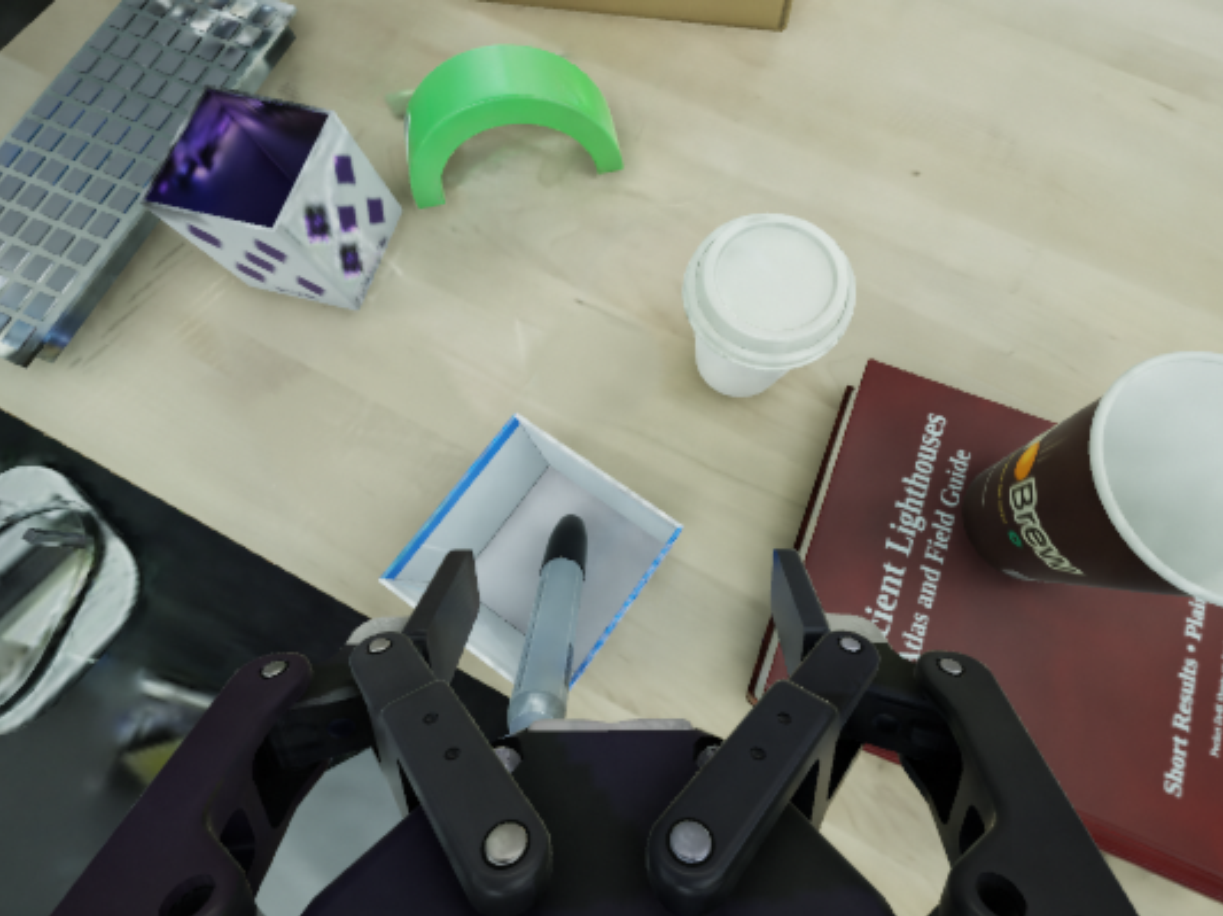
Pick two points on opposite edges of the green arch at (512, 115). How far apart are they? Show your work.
Actual span ≈ 12.8 cm
Opposite edges: (404, 137), (602, 98)
Span in the image = √((602 - 404)² + (137 - 98)²) = 202 px
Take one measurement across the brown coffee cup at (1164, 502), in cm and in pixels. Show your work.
Actual span ≈ 8.7 cm
Opposite edges: (1152, 594), (1186, 351)
Span in the image = √((1186 - 1152)² + (594 - 351)²) = 245 px
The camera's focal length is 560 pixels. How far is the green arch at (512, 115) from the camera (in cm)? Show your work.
Distance = focal length · actual span / span in the image = 560 · 12.8 / 202 = 35.5 cm
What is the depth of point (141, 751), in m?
1.097
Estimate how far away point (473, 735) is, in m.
0.092
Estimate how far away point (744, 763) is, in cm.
8.8
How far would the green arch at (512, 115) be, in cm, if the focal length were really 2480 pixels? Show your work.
Distance = focal length · actual span / span in the image = 2480 · 12.8 / 202 = 157.1 cm
